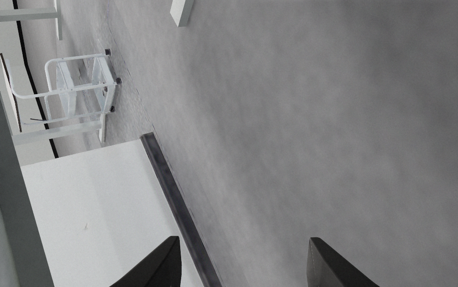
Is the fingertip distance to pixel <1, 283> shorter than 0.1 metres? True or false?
False
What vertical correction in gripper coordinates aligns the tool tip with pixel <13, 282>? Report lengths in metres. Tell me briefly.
Go 0.260 metres down.
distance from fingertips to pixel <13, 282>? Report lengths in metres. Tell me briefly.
Distance is 0.445 metres.
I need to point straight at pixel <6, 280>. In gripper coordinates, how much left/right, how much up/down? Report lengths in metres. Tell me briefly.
It's 0.247 metres to the left and 0.214 metres down.
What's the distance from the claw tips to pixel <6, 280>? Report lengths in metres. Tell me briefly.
0.379 metres away.
